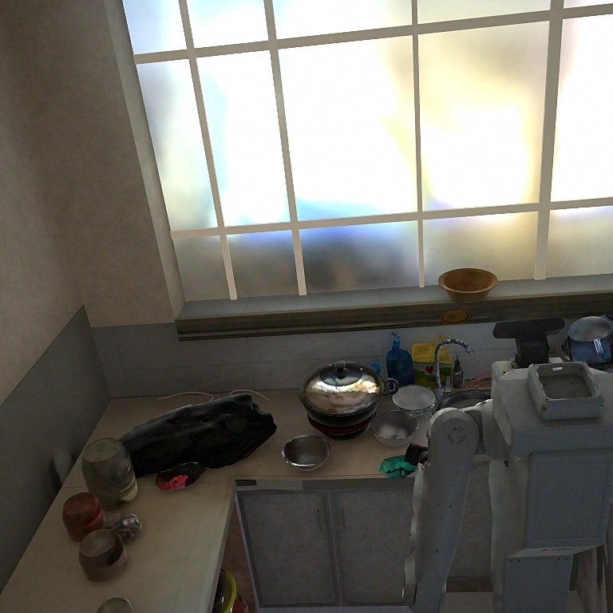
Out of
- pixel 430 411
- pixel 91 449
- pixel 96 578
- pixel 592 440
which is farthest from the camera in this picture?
pixel 430 411

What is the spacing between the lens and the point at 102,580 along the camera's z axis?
208.9 cm

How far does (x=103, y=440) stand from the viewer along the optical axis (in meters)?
2.38

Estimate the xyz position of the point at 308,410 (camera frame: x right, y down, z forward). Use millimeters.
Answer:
(8, 409, 2553)

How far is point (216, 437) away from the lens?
251.8cm

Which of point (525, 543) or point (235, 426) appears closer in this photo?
point (525, 543)

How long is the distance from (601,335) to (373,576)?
1.31 metres

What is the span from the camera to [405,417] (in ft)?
8.61

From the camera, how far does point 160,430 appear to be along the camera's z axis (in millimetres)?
2605

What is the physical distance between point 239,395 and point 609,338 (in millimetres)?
1479

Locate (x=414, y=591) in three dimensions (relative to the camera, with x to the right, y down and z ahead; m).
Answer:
(0.275, 0.724, 1.654)

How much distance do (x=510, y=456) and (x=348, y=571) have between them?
4.328 feet

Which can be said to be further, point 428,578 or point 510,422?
point 428,578

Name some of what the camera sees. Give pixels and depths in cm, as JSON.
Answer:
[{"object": "orange-brown bowl", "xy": [471, 284], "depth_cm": 281.6}, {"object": "large steel domed lid", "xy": [320, 386], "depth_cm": 253.1}, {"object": "black pot", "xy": [352, 429], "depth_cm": 253.4}, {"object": "small steel bowl", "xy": [299, 454], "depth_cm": 254.5}, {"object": "dark bag", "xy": [191, 426], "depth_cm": 258.6}, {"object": "jar", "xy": [87, 508], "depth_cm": 222.8}]

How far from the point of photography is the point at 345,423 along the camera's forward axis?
2.50m

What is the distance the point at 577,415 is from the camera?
1380mm

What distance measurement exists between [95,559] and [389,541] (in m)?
1.12

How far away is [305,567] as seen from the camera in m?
2.65
